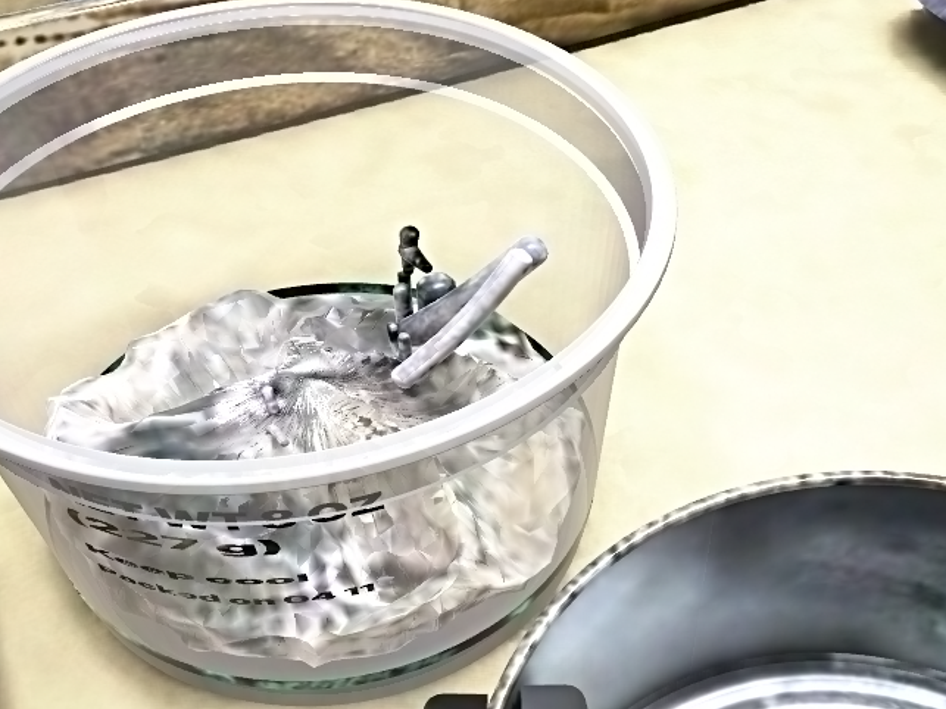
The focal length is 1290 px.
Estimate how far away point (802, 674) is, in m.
0.163
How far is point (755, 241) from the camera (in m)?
0.286
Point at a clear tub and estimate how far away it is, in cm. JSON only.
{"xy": [297, 352], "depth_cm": 22.2}
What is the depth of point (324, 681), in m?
0.193
